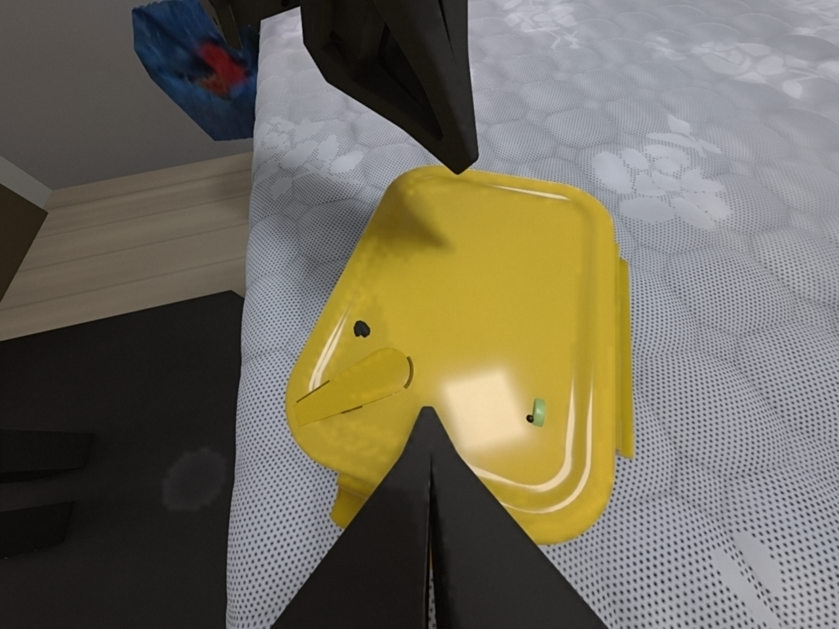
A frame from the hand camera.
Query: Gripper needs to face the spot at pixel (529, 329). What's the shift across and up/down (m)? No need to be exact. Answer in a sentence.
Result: For the TCP to aim directly at the spot at pixel (529, 329), the required in-plane correction is 0.05 m right and 0.02 m up.
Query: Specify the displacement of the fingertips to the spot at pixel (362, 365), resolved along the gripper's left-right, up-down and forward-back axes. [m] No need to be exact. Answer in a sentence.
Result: I can touch the spot at pixel (362, 365) with my fingertips by moving 0.03 m left, 0.01 m up and 0.02 m forward.
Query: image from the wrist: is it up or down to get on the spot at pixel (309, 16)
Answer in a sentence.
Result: In the wrist camera image, pointing straight at the spot at pixel (309, 16) requires the gripper to move up.
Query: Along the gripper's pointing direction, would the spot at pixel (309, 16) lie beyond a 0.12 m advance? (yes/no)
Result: no
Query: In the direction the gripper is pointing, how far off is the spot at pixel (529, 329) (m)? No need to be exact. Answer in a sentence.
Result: Only counting the approach direction, the spot at pixel (529, 329) is forward of the fingertip plane by 0.04 m.
